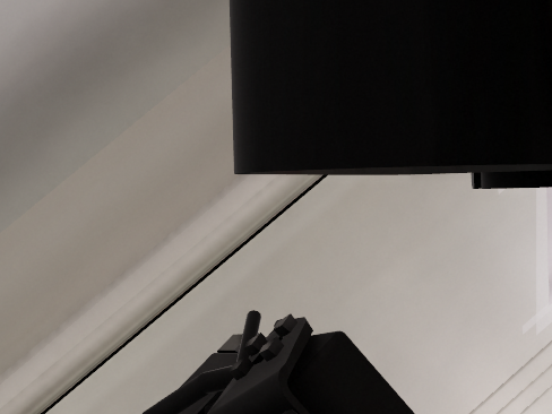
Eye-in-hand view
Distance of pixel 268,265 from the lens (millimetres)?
576
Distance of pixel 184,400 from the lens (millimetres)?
244
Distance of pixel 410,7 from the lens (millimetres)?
42
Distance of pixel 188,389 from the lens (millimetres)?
243
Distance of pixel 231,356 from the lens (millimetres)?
280
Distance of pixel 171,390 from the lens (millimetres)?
608
